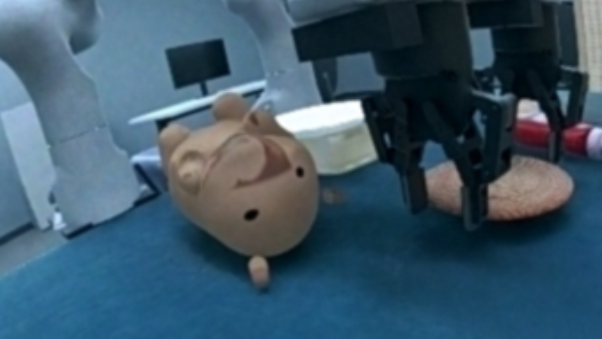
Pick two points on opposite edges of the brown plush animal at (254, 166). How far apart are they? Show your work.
Physical span ≈ 12.6 cm
Opposite edges: (198, 225), (289, 131)
Apparent span = √((289 - 198)² + (225 - 131)²) = 131 px
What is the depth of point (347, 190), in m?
0.500
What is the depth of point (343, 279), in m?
0.318
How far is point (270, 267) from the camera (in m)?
0.361
